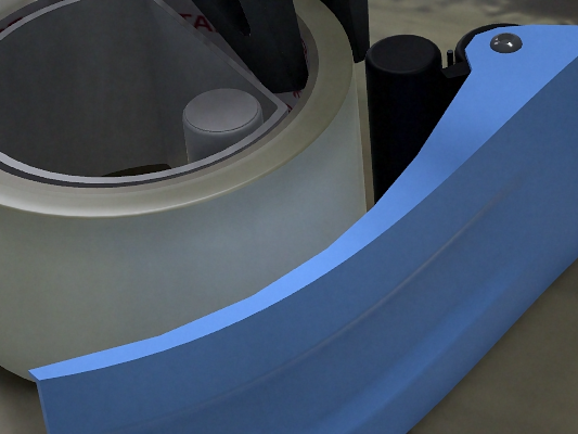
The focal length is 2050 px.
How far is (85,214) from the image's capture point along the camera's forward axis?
391mm

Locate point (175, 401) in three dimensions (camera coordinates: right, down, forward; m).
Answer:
(-0.020, 0.032, 0.360)

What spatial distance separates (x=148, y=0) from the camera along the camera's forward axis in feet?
1.479

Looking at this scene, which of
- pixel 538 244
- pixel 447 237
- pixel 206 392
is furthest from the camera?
pixel 538 244

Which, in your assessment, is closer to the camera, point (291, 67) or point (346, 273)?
point (346, 273)

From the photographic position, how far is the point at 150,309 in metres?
0.404

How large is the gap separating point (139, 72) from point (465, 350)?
10.5 cm

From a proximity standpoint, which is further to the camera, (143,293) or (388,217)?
(143,293)

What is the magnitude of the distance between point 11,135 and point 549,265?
12.1cm

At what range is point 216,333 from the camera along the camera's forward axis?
13.99 inches

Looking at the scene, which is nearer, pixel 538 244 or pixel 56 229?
pixel 56 229

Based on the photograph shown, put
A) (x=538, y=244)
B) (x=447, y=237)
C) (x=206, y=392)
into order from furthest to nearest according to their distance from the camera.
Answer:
(x=538, y=244) → (x=447, y=237) → (x=206, y=392)

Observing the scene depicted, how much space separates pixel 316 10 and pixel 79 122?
0.214ft

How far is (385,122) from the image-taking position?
0.420 meters

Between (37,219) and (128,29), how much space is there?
0.258ft

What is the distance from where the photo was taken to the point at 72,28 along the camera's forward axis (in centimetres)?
45.4

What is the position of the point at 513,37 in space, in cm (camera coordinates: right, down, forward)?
(4.6, -3.6, 41.6)

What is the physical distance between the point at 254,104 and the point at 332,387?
6.1cm

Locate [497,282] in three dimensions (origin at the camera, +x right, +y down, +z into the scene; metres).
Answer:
(0.042, 0.013, 0.419)

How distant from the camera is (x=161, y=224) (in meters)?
0.391

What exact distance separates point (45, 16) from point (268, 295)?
0.115 m

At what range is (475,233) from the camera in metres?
0.405

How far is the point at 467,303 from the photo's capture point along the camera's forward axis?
1.355ft
